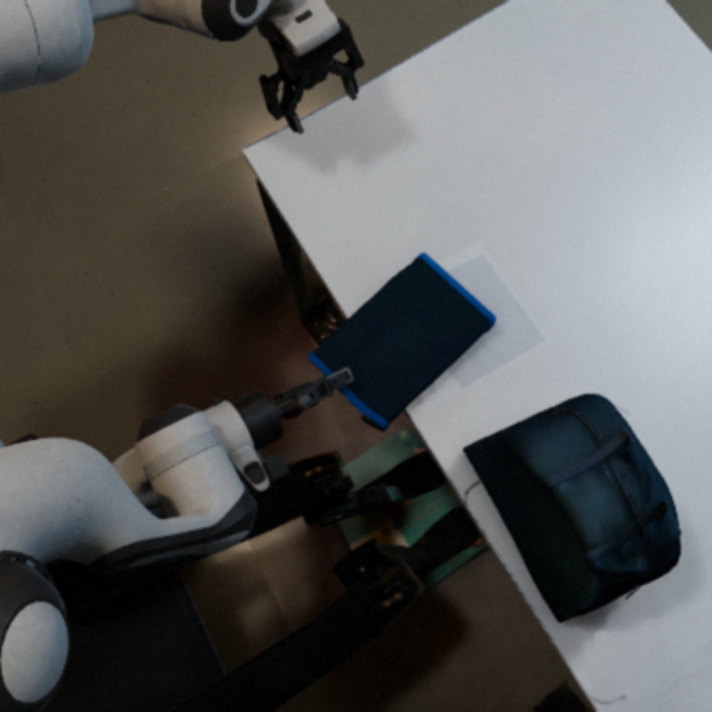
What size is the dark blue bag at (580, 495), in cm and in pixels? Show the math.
Real size: about 23.5 cm
Edges: (536, 414), (633, 594)
Size in the image = sqrt((633 - 536)^2 + (594 - 414)^2) = 204 px
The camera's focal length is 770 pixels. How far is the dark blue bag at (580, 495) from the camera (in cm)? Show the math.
Depth = focal length * real size / size in the image = 770 * 23.5 / 204 = 88.7 cm
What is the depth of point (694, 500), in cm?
110.0
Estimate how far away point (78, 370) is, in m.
1.976
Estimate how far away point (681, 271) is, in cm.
120.8
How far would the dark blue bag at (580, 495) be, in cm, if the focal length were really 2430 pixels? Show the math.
Depth = focal length * real size / size in the image = 2430 * 23.5 / 204 = 279.9 cm
